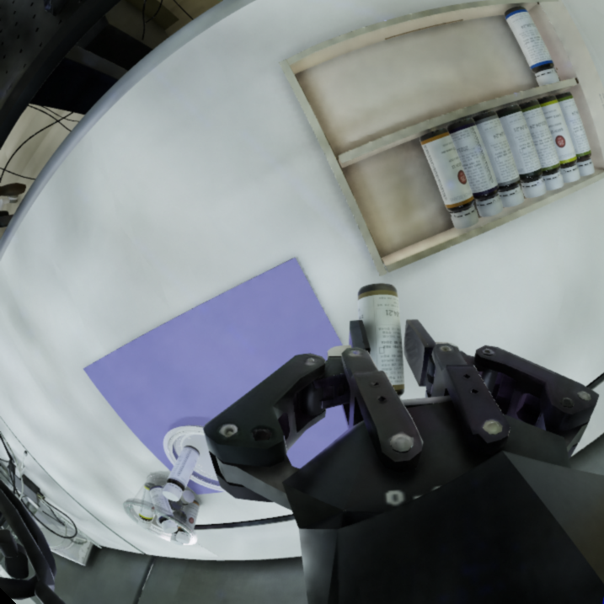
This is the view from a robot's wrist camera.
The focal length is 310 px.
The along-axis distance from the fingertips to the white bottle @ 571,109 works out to 2.2 inches.
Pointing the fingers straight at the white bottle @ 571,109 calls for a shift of 7.2 inches to the right and 6.8 inches up.
